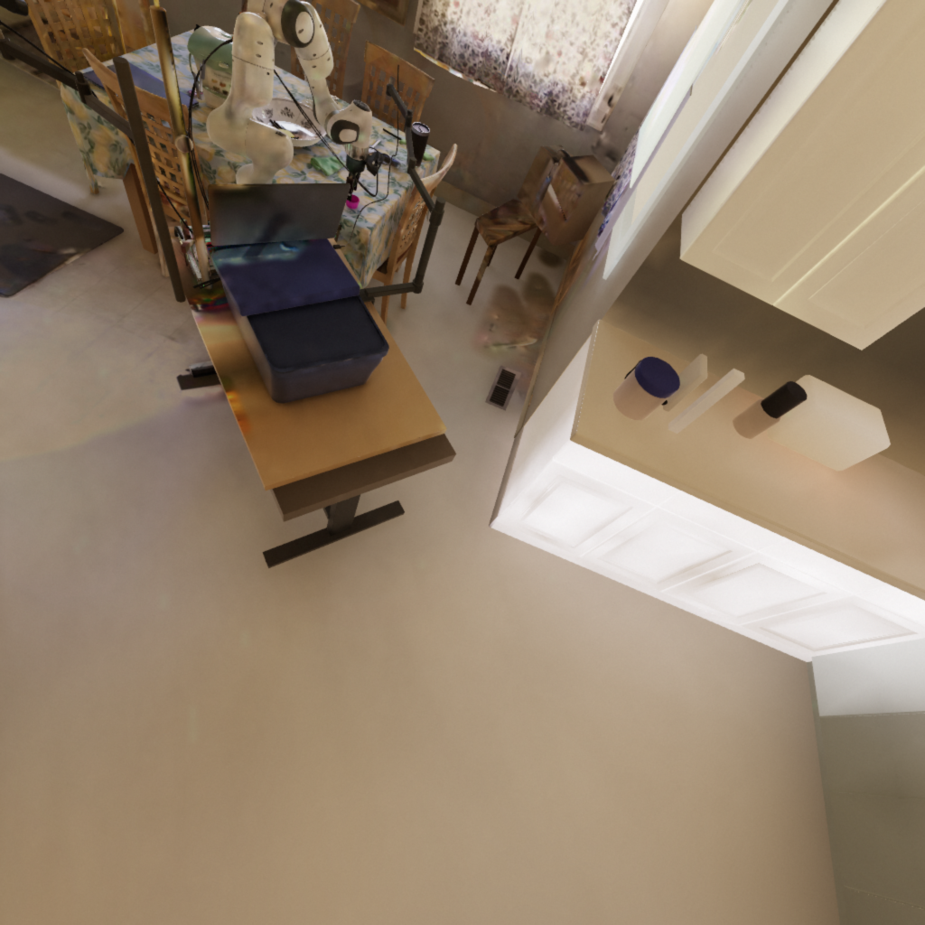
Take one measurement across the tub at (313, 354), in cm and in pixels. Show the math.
Physical span ~ 40.0 cm
Opposite edges: (246, 344), (371, 315)
Span in the image = sqrt((371 - 246)**2 + (344 - 315)**2) = 128 px
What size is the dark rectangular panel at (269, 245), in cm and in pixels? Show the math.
Physical span ~ 37.8 cm
Opposite edges: (205, 252), (328, 240)
Span in the image = sqrt((328 - 205)**2 + (252 - 240)**2) = 124 px
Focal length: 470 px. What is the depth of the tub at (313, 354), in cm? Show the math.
Depth = focal length * physical span / span in the image = 470 * 40.0 / 128 = 146.9 cm
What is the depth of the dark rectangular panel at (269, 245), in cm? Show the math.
Depth = focal length * physical span / span in the image = 470 * 37.8 / 124 = 143.3 cm
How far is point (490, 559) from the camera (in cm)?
226.0
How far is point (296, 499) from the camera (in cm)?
136.9
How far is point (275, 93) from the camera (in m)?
2.314
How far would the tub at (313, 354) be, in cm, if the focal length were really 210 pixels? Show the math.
Depth = focal length * physical span / span in the image = 210 * 40.0 / 128 = 65.6 cm
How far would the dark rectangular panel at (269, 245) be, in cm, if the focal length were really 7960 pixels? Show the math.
Depth = focal length * physical span / span in the image = 7960 * 37.8 / 124 = 2426.5 cm
